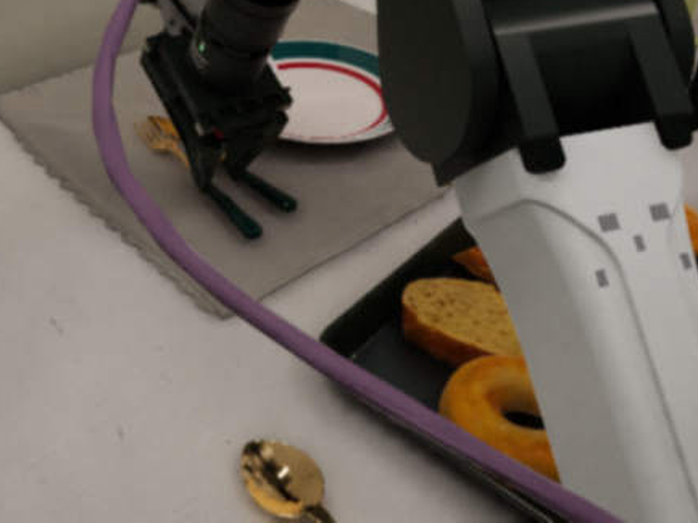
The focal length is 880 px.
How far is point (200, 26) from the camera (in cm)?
61.7
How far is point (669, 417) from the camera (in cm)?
26.3
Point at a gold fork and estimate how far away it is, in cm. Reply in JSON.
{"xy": [236, 220], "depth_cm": 69.7}
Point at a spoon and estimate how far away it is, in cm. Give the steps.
Pixel: (279, 485)
Edge pixels: (245, 481), (323, 481)
Span in pixels = 323 - 245 = 78 px
Real span ≈ 4.5 cm
Depth = focal length · real span / span in pixels = 880 · 4.5 / 78 = 50.8 cm
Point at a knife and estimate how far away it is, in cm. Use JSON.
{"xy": [290, 205], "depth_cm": 71.5}
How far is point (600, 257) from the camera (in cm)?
27.5
